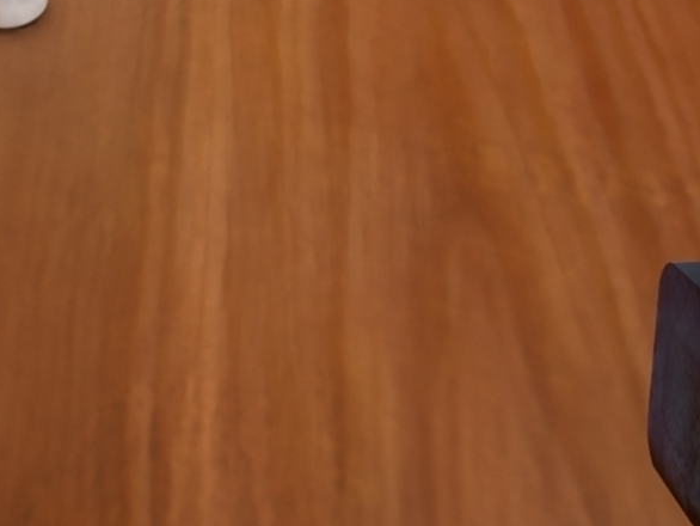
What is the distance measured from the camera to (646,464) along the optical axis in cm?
21.9

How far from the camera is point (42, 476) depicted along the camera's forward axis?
0.209 metres

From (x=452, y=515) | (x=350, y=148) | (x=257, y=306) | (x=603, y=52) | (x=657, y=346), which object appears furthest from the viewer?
(x=603, y=52)

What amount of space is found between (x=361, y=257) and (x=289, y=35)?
65 millimetres

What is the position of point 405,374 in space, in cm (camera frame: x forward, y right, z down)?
(22.7, 1.0, 2.0)

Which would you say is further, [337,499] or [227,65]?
[227,65]

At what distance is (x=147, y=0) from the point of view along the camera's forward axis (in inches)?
11.29

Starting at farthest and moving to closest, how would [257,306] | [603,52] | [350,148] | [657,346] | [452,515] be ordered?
[603,52]
[350,148]
[257,306]
[452,515]
[657,346]

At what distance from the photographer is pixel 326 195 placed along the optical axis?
25.3 cm

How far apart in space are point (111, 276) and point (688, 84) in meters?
0.133

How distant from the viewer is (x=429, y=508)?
21.1 cm

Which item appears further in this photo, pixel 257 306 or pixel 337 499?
pixel 257 306

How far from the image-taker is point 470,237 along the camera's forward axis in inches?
9.77

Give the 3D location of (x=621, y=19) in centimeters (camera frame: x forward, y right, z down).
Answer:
(29.2, 6.2, -5.6)

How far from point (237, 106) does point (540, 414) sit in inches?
3.65

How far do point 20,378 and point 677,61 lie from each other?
15.9 centimetres

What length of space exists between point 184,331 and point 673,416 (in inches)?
4.69

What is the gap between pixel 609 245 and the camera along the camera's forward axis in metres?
0.249

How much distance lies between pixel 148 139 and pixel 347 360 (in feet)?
0.220

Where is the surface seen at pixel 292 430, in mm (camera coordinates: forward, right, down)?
(218, -10, 29)

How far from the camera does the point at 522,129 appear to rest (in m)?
0.268

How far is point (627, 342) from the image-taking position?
235 millimetres
